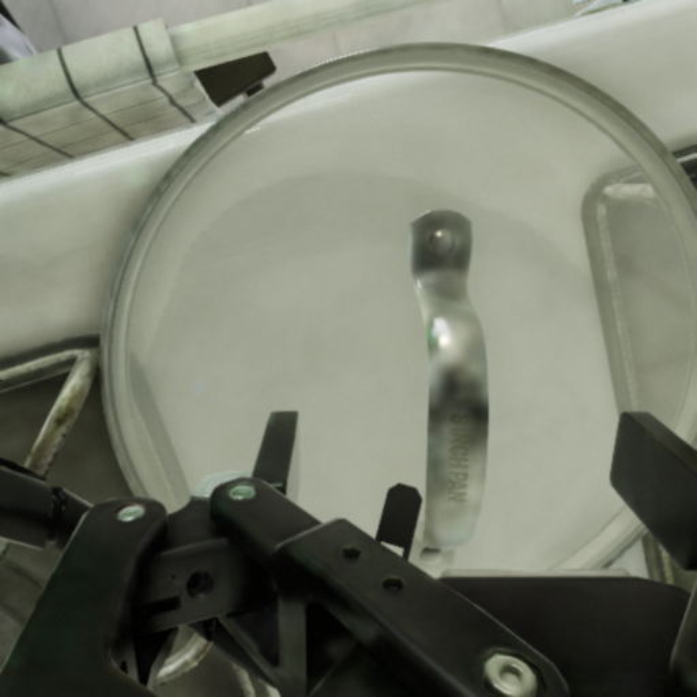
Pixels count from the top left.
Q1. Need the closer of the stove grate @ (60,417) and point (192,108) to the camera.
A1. stove grate @ (60,417)

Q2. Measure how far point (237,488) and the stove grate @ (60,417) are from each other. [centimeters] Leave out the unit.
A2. 8.9

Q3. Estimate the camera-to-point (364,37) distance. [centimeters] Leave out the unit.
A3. 104.8

